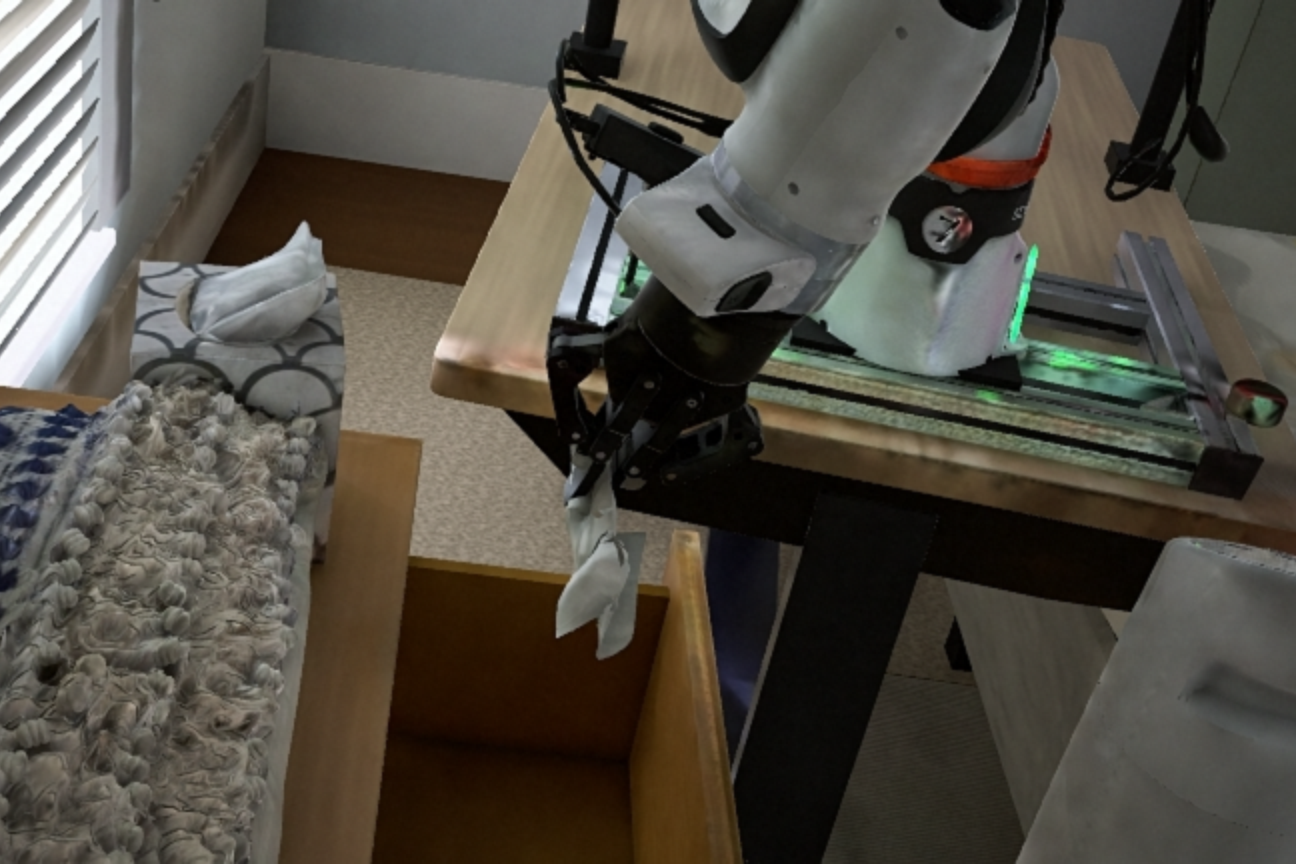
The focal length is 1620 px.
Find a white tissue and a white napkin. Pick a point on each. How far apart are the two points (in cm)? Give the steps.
White tissue: at (271, 287), depth: about 87.7 cm
White napkin: at (613, 609), depth: about 82.6 cm
Offset in the image plane: about 25.0 cm
Depth offset = 87.7 - 82.6 = 5.1 cm
Straight-line distance = sqrt(offset in the image plane^2 + depth offset^2) = sqrt(25.0^2 + 5.1^2) = 25.5 cm
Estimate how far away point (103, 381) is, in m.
2.287
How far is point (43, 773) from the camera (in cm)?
58.2
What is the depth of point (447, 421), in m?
2.544
